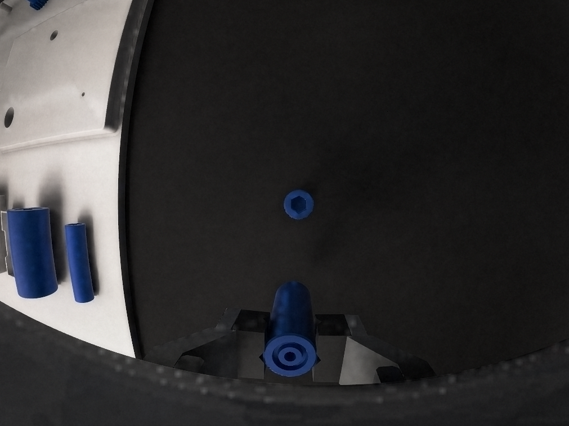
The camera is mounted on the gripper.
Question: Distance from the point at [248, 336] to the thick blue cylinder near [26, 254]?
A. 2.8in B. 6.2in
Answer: B

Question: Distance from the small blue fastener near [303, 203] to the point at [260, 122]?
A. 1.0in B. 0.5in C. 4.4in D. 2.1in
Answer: D

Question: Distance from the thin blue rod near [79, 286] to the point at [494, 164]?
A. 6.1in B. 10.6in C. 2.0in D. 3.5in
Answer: B

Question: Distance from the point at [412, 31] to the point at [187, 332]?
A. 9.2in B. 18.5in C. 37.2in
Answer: A

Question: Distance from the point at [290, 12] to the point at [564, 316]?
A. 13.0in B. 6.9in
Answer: A

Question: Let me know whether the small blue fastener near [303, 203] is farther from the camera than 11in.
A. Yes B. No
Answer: B

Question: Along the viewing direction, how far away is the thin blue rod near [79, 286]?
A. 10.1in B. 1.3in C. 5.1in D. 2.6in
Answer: C

